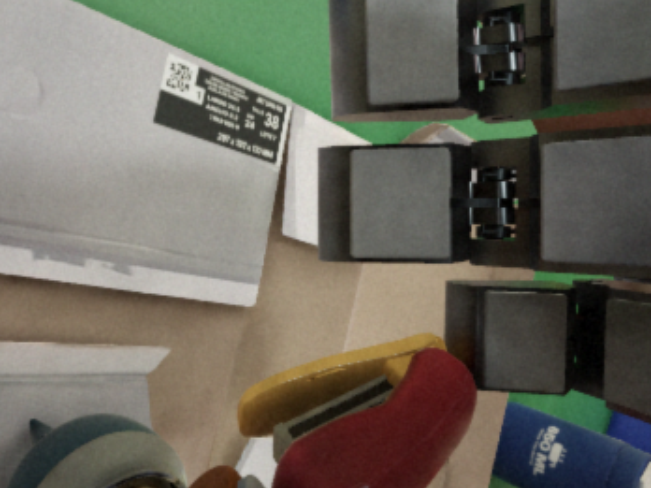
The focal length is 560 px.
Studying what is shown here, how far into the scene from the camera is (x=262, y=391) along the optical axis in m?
0.14

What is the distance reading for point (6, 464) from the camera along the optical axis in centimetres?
26.5

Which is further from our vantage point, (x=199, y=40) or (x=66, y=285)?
(x=199, y=40)

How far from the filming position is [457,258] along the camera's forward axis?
139 mm

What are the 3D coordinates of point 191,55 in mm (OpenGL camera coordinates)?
(-76, 108, -308)

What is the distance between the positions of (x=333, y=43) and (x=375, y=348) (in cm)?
7.9

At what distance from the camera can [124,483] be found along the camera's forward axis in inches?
9.12

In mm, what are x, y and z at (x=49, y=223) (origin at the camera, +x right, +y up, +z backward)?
(-137, 10, -264)

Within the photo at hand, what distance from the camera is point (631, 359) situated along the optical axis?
145 mm

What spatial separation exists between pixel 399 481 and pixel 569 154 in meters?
0.08

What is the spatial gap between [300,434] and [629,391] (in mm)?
81

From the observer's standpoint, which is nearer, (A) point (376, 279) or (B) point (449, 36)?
(B) point (449, 36)

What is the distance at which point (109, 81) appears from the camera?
0.28 m

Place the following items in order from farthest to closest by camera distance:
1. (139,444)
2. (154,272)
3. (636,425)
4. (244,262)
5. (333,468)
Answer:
(636,425) > (244,262) > (154,272) > (139,444) > (333,468)

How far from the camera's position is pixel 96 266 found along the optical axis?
0.28 m

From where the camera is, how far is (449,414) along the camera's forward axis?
0.14m

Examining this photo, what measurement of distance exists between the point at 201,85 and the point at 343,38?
20.4 centimetres
